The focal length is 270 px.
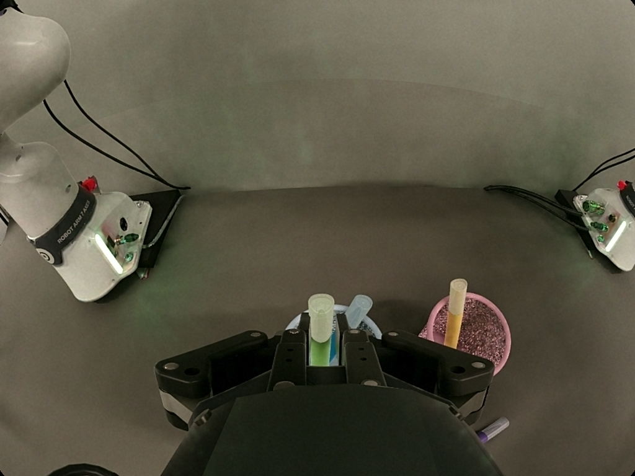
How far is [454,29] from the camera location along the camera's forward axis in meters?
0.279

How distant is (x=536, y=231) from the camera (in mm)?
413

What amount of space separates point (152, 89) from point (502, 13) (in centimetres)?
57.1

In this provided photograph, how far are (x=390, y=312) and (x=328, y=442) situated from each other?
32.8cm

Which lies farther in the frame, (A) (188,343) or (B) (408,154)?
(B) (408,154)

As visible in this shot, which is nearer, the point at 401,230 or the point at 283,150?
the point at 401,230

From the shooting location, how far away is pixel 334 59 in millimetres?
333

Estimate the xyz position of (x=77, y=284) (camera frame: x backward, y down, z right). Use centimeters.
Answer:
(-29.2, 7.0, -36.3)

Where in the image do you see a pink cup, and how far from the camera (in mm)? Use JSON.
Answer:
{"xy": [501, 364], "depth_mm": 185}

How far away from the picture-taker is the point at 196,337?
0.314 meters

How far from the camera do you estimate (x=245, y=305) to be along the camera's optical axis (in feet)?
1.135

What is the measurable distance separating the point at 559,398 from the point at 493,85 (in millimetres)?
494

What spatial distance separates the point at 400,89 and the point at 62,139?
2.242 ft

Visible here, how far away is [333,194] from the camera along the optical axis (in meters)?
0.483

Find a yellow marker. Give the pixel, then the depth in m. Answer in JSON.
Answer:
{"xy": [454, 333], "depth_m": 0.240}

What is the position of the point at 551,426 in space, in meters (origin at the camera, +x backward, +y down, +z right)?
(-0.197, 0.247, 0.308)

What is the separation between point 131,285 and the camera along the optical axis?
1.196 ft

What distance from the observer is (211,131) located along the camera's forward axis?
1.370ft

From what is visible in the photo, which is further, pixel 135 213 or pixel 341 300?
pixel 135 213
